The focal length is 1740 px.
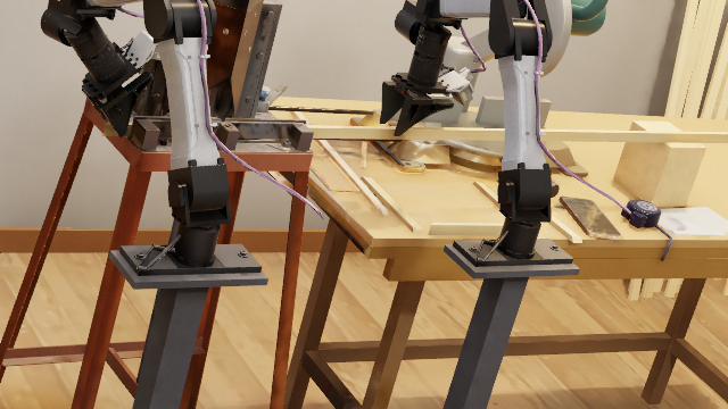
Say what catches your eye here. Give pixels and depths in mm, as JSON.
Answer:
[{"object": "dark blue tape measure", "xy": [651, 219], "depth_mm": 3554}, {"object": "long pale wood strip", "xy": [336, 133], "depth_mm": 3184}]

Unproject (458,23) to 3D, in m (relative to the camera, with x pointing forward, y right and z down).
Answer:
(3.199, 0.175, -0.333)

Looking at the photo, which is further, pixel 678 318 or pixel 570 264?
pixel 678 318

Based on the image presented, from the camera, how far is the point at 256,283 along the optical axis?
2667mm

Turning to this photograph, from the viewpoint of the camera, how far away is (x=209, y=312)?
351.0 centimetres

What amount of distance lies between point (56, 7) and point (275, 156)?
46.8cm

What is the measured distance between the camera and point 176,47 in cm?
259.1

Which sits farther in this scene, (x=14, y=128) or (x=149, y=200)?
(x=149, y=200)

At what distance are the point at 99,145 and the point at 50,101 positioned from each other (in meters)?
0.195

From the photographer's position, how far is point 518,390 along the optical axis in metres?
4.537

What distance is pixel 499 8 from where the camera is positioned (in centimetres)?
295.4

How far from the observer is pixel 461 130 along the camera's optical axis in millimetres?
3337

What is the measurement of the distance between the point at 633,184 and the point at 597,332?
1.320m

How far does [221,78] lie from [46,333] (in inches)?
54.88

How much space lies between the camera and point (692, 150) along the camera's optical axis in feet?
12.029

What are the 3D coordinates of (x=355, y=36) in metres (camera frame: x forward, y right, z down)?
(4.712, -0.023, -0.454)

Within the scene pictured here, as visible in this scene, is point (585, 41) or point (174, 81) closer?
point (174, 81)

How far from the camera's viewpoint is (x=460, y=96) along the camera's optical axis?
3.267 metres
